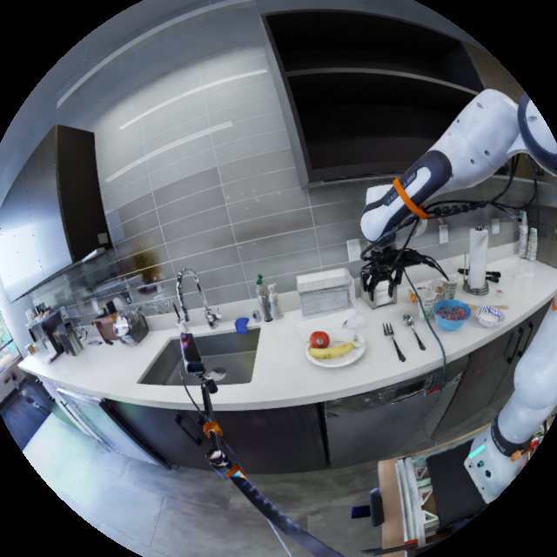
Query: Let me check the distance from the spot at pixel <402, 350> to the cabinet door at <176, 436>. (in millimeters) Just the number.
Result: 1071
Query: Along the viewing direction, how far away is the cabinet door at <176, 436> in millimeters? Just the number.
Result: 749
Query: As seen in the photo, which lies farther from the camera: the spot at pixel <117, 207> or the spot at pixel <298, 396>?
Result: spot at pixel <117, 207>
